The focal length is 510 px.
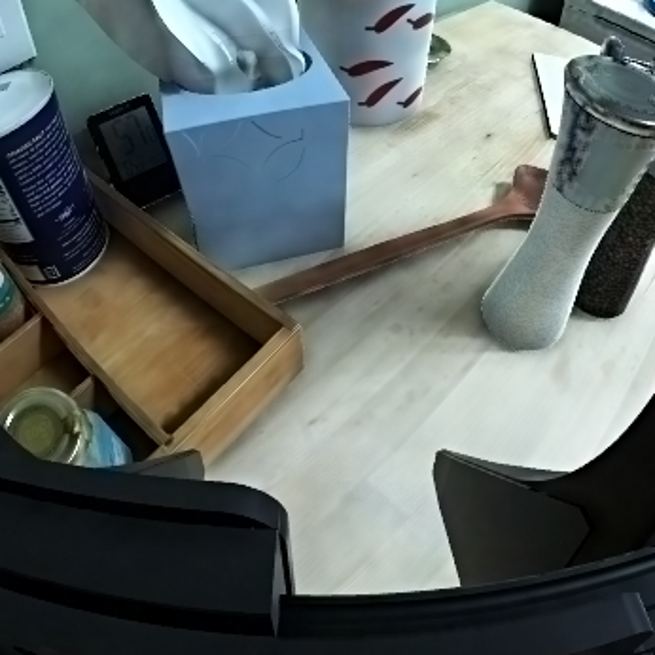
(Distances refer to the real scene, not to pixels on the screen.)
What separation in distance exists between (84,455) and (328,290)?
0.207 metres

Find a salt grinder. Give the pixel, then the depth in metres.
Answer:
(525, 284), 0.297 metres

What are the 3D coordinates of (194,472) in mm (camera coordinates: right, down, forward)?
(-40, 45, 147)

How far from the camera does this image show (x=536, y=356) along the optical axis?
33.0 centimetres

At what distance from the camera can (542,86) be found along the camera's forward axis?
0.509 meters

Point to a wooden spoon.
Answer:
[349,265]

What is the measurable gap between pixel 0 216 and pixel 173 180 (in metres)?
0.159

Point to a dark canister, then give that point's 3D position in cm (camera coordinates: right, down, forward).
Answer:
(63,214), at (-18.0, -7.0, 30.5)

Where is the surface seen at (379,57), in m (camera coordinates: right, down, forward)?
(0.047, -0.234, 0.395)

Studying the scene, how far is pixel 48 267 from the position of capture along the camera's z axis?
0.327 meters

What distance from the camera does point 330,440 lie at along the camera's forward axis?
11.86 inches

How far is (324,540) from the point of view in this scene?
26.9cm

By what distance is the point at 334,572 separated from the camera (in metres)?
0.259

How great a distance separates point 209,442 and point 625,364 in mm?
285

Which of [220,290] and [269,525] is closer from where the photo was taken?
[269,525]

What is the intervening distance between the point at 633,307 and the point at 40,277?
0.454 m

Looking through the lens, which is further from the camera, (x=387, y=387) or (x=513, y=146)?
(x=513, y=146)

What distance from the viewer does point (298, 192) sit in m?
0.320

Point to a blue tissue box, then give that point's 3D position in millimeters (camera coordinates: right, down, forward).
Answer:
[284, 186], at (-27, -90, 312)

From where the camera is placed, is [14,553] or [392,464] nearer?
[14,553]

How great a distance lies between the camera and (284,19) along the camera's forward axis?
265mm
